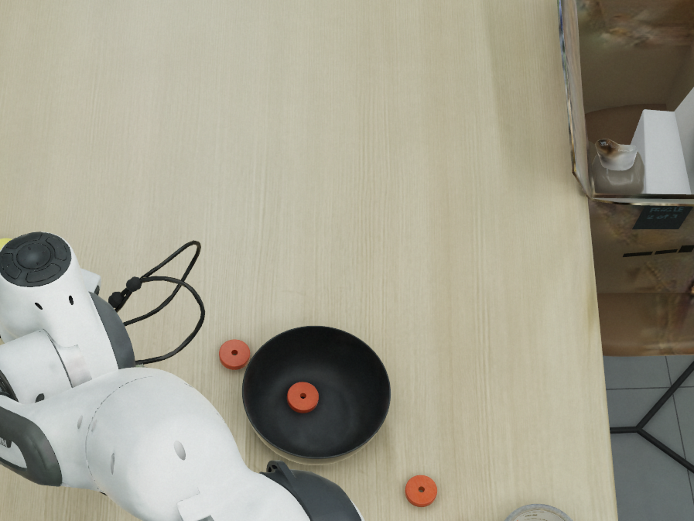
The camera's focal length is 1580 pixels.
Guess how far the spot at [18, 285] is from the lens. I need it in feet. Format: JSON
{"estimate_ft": 4.8}
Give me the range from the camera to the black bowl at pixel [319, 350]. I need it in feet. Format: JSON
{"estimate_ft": 6.2}
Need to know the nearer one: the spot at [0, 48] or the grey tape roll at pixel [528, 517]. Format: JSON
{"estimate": "grey tape roll at pixel [528, 517]"}
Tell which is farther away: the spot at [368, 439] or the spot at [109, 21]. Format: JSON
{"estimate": "spot at [109, 21]"}
